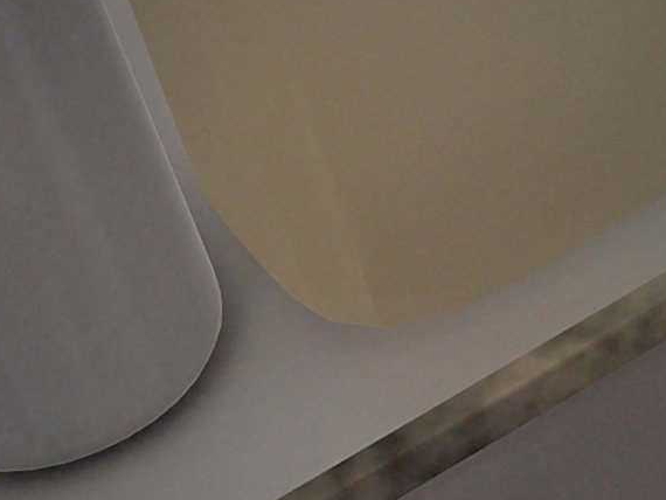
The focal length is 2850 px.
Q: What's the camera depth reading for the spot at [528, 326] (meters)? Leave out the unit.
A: 0.487
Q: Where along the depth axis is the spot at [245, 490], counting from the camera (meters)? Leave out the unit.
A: 0.474
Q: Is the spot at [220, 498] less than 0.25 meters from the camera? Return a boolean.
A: False
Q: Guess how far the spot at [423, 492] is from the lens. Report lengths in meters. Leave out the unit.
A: 0.481
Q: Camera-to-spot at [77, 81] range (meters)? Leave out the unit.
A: 0.450
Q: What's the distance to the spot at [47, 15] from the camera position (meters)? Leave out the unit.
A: 0.441
